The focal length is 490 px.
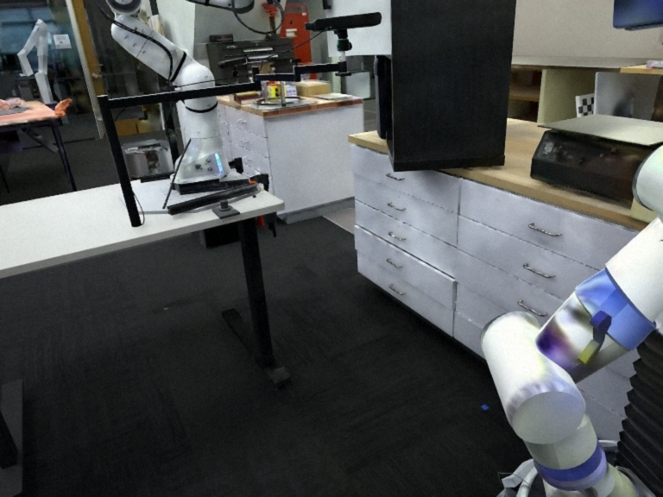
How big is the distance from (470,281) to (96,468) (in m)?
1.508

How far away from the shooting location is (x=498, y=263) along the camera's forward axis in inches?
67.97

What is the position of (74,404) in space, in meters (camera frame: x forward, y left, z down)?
(2.010, 1.058, 0.642)

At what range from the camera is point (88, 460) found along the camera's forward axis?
1.736m

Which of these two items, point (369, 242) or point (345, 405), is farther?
point (369, 242)

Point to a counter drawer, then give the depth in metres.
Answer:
(495,252), 1.727 metres

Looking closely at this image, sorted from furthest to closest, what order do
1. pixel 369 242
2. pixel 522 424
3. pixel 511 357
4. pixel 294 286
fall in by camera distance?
pixel 294 286 → pixel 369 242 → pixel 511 357 → pixel 522 424

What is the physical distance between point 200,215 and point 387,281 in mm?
1154

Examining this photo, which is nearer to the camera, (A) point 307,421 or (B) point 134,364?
(A) point 307,421

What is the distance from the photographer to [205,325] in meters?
2.495

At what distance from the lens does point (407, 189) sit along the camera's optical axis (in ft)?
6.843

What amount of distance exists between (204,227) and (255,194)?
28.6cm

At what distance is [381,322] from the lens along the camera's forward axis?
2.429 metres

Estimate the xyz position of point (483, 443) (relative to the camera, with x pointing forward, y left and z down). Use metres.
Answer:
(1.698, -0.530, 0.680)

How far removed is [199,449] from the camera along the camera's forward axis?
1753 mm

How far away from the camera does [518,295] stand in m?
1.677

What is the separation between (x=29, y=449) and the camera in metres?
1.792

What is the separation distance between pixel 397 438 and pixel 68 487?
3.696 ft
